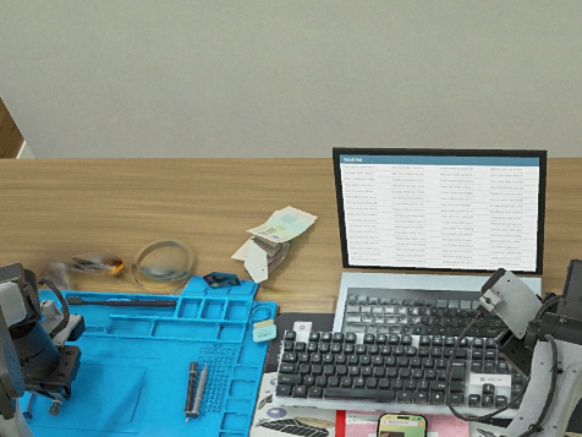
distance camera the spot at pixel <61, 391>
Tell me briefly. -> About 5.2 feet.
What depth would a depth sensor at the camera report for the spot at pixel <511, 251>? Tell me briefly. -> I'd estimate 5.3 feet.
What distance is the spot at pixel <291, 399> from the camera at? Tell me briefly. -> That's 5.1 feet.
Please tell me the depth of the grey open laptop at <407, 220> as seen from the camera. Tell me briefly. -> 5.3 feet, roughly.
